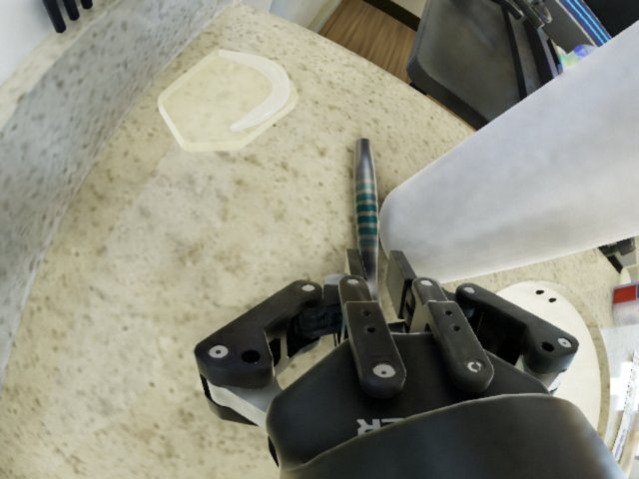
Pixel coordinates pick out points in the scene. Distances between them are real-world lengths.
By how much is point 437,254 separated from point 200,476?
0.569ft

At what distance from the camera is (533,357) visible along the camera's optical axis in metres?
0.08

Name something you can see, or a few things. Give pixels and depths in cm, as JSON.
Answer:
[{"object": "black comb", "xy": [55, 20], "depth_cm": 7.0}]

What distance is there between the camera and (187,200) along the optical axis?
0.532ft

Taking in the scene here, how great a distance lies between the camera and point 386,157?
0.714ft

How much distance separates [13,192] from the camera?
85mm

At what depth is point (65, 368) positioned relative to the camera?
0.382 ft

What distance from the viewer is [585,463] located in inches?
0.98

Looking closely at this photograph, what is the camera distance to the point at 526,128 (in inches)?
3.73

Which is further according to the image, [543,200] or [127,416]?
[127,416]

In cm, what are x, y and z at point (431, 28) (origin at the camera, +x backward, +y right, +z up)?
(-29.6, 13.1, 24.6)

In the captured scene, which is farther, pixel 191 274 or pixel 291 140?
pixel 291 140

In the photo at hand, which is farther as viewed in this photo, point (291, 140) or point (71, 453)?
point (291, 140)

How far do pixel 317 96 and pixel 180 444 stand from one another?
234mm

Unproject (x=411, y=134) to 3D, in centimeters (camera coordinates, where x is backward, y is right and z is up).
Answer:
(-23.4, 7.3, 8.3)

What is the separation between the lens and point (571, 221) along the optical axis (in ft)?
0.29

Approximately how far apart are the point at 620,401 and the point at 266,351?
0.59m

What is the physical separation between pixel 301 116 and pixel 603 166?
177 mm
